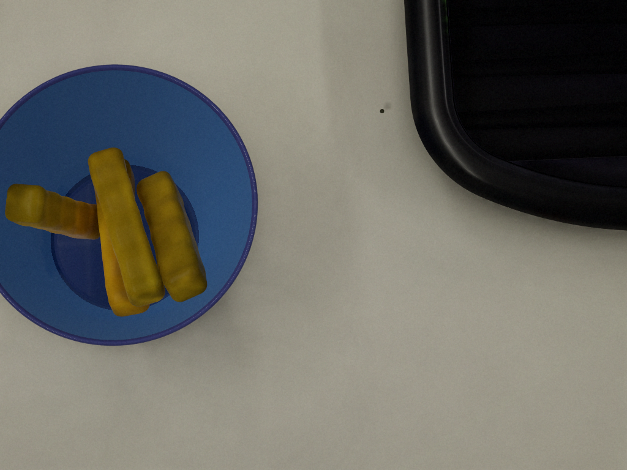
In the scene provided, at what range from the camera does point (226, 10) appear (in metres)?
0.517

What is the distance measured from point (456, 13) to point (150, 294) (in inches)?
5.71

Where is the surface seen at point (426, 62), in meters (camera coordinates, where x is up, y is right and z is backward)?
(0.054, 0.035, -0.490)

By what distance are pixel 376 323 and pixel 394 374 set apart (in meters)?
0.018

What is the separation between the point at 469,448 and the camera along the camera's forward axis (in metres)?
0.506

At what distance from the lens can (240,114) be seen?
20.20 inches

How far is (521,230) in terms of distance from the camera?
1.693 feet

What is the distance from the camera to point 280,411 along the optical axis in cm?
50.2

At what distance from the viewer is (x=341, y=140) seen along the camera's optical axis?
51.5 cm

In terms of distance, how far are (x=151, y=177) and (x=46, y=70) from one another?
0.053 meters

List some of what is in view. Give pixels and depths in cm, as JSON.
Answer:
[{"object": "yellow fry", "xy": [130, 250], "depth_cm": 46.5}]

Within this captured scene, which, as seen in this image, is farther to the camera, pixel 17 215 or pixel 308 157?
pixel 308 157

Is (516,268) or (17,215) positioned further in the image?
(516,268)

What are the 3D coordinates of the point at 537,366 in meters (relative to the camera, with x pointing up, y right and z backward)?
(-0.043, 0.073, -0.511)

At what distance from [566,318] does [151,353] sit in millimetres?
136

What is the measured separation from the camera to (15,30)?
0.511 metres

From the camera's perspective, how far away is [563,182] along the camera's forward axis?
488mm

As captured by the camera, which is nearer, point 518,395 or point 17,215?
point 17,215
